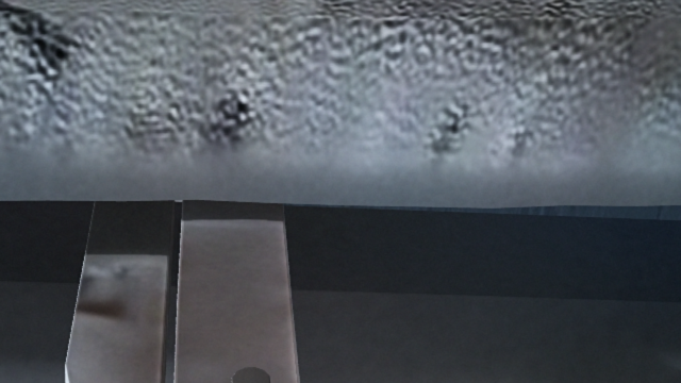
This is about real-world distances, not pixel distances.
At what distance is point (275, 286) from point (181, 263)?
0.027 metres

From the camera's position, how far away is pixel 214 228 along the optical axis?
41.7 cm

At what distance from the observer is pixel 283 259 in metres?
0.404

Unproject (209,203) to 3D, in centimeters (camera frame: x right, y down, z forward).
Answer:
(-3.7, 0.3, 43.1)

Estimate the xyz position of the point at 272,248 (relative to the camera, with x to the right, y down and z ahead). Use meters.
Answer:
(-0.018, 0.015, 0.409)

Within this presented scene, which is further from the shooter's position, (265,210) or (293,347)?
(265,210)

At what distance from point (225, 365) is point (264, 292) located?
0.036 meters

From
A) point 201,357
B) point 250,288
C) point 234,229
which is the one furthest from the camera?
point 234,229

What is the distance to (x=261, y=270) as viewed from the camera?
39.8 centimetres

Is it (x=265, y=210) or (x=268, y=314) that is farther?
(x=265, y=210)

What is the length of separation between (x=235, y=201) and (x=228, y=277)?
0.144 feet

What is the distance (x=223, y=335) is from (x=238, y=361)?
0.012 m

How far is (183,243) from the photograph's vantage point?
0.409 m

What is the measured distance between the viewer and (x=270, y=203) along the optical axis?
17.07 inches

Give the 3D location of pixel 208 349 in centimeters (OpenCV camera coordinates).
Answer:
(-3.1, 3.7, 36.2)

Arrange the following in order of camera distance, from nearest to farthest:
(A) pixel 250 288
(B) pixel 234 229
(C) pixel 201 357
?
(C) pixel 201 357 < (A) pixel 250 288 < (B) pixel 234 229

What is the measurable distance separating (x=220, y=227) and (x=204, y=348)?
62 mm

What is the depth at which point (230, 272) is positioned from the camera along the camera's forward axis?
1.298 ft

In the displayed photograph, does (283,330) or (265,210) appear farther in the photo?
(265,210)

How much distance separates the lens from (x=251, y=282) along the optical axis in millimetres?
392

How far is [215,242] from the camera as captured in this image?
0.410 metres

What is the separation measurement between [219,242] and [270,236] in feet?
0.047

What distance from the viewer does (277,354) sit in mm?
361
